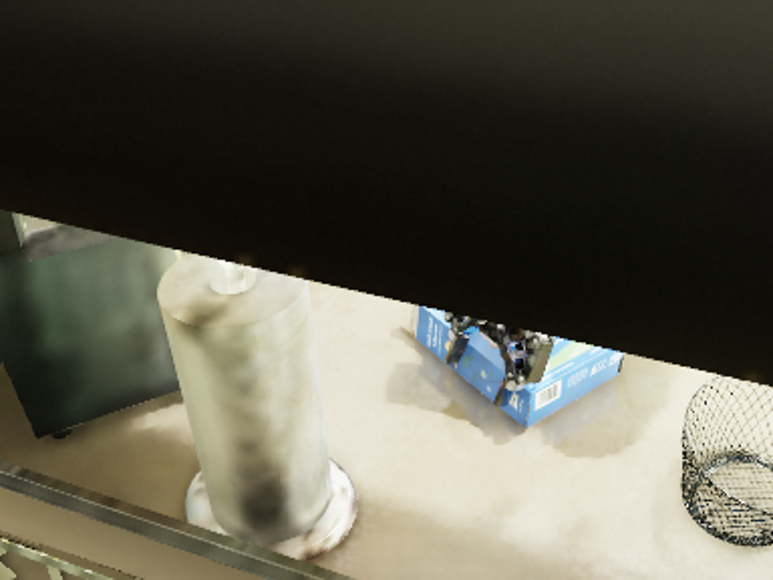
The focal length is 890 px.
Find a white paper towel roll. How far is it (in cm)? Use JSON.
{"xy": [228, 355], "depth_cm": 75.3}
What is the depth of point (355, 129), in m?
0.492
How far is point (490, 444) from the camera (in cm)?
104.5
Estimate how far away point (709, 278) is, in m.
0.465
